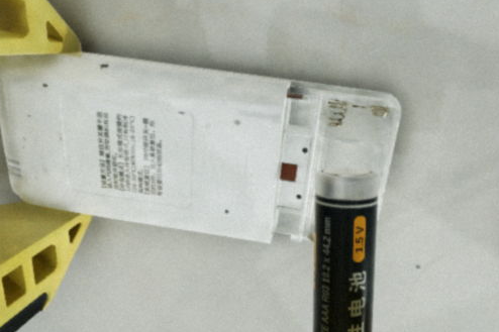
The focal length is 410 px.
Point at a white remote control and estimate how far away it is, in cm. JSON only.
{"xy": [116, 124], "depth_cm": 12.4}
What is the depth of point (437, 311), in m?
0.16
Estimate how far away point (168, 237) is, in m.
0.16
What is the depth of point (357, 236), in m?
0.06
